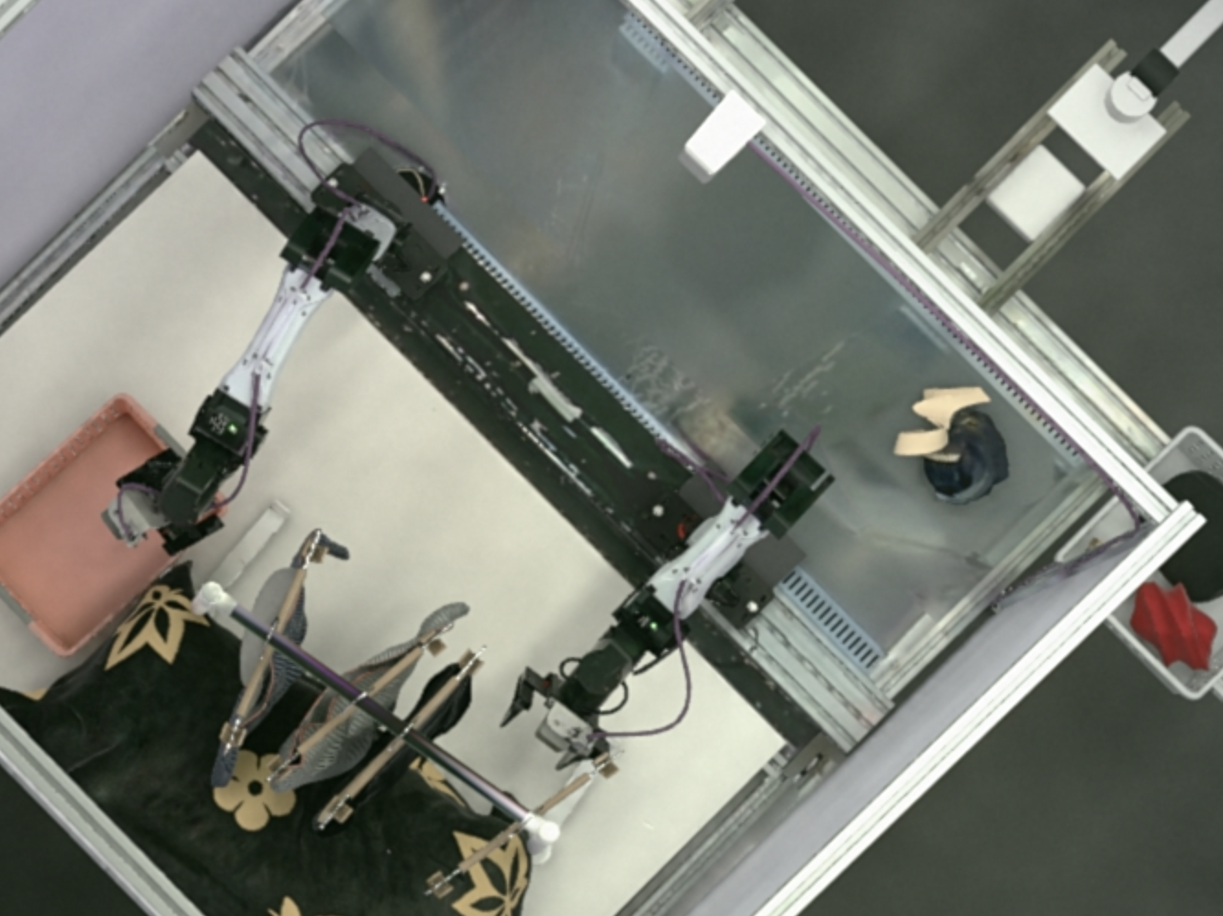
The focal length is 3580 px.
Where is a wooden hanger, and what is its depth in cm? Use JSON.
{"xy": [355, 788], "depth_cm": 419.1}
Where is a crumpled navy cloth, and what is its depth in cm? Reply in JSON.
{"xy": [957, 478], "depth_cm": 467.7}
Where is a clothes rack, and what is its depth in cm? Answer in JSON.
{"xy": [230, 566], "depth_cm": 467.8}
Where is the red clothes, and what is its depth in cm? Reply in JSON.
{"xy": [1190, 639], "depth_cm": 455.7}
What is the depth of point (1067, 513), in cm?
473.5
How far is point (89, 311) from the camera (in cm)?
473.4
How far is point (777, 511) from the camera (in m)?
4.300
